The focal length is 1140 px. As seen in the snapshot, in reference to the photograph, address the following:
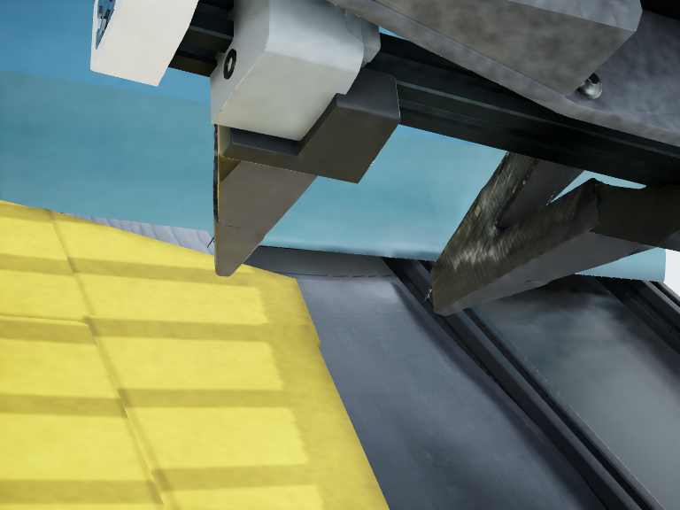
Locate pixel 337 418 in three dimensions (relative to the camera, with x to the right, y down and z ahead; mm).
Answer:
(-1, 38, 264)

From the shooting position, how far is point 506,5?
151mm

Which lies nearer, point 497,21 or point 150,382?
point 497,21

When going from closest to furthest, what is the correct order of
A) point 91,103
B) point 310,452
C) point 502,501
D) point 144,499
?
point 144,499
point 310,452
point 502,501
point 91,103

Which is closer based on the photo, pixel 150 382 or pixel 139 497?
pixel 139 497

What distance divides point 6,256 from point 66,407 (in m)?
0.059

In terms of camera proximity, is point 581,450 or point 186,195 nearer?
point 581,450

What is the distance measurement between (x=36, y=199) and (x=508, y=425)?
22.0 cm

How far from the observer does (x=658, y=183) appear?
0.690 feet

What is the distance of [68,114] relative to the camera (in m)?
0.477

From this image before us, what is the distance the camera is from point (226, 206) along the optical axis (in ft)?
0.709

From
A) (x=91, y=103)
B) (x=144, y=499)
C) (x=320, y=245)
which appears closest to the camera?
(x=144, y=499)

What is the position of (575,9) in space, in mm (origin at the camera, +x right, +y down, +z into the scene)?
(31, -32, 150)

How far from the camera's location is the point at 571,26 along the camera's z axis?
152 millimetres

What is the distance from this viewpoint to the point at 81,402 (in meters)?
0.236

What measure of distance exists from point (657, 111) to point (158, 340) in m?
0.138

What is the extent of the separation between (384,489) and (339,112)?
0.929 feet

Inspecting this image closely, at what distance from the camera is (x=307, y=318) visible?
30.2 centimetres

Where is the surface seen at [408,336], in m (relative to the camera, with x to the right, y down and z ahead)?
(0.032, 0.039, 0.538)

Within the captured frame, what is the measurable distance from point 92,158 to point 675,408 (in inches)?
12.39

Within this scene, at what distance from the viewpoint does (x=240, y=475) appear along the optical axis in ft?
0.765

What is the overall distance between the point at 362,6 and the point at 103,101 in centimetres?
34.7

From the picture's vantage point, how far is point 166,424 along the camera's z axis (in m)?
0.240
